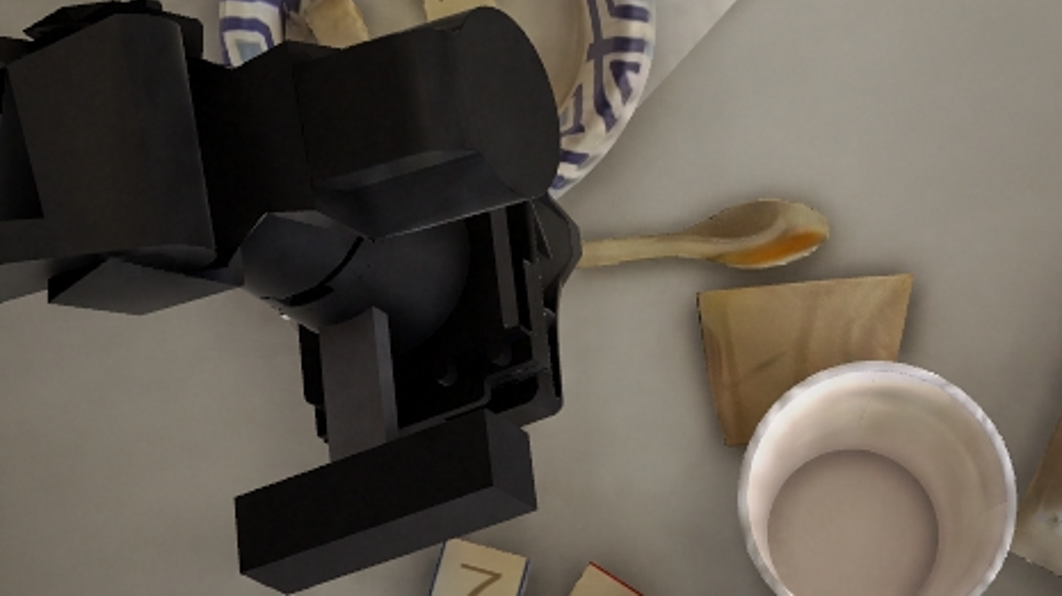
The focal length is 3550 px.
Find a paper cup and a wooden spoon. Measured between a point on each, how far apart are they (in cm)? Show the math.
Paper cup: at (869, 446), depth ≈ 124.0 cm
Wooden spoon: at (784, 243), depth ≈ 126.6 cm
Gap across the image ≈ 7.6 cm
Depth gap = 126.6 − 124.0 = 2.6 cm
Distance = √(gap across the image² + depth gap²) = √(7.6² + 2.6²) = 8.0 cm
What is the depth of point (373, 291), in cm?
107.1
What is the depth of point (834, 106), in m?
1.28
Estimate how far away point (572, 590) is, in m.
1.21
